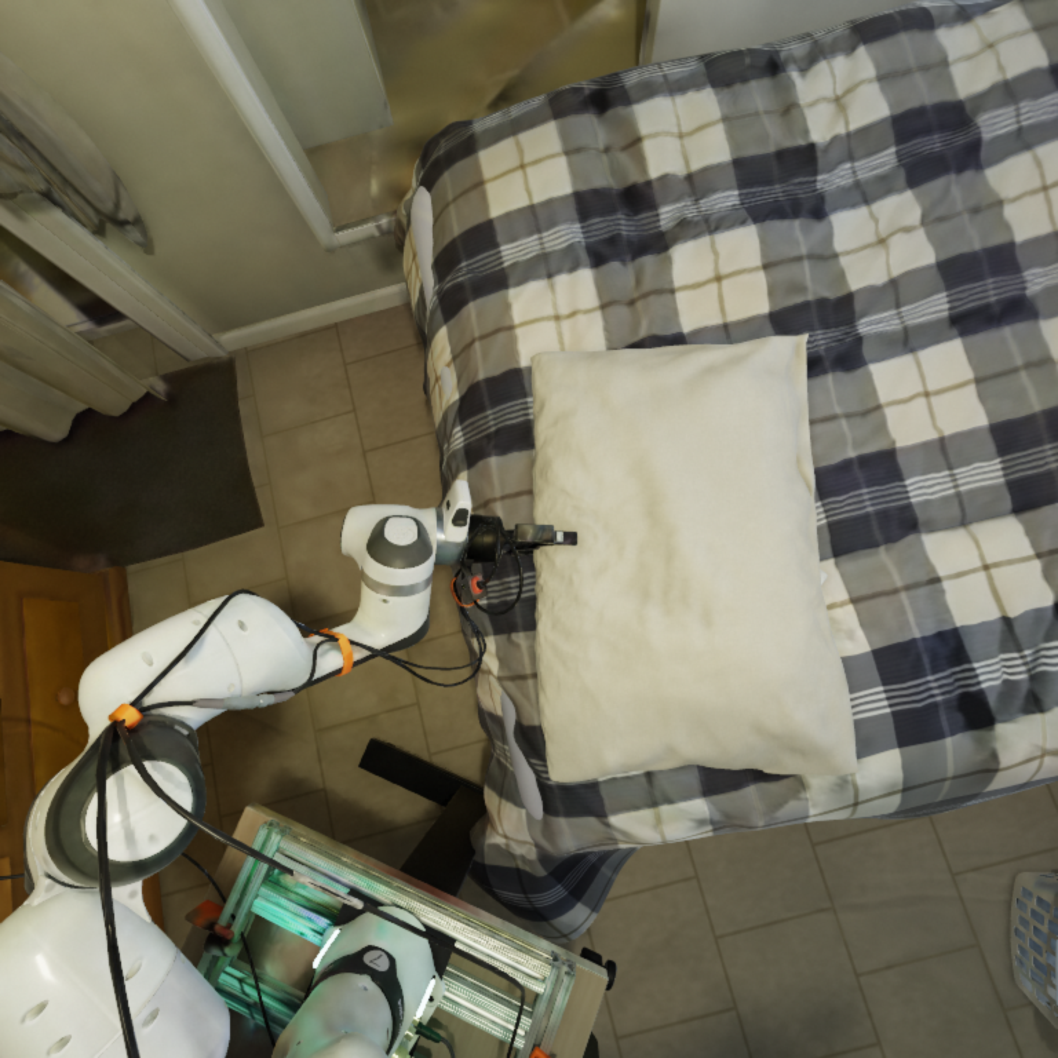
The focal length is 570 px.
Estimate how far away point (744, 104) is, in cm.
107.8
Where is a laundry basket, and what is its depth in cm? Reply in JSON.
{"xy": [1043, 885], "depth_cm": 133.6}
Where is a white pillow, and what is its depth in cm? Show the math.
Location: (708, 637)
Edges: (672, 345), (700, 765)
Size in pixels = √((700 − 672)² + (765 − 345)²) = 421 px
Real size ≈ 66.3 cm
Distance from the camera = focal length × real size ÷ size in pixels = 570 × 66.3 ÷ 421 = 89.8 cm
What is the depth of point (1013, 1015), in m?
1.386
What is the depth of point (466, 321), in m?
1.090
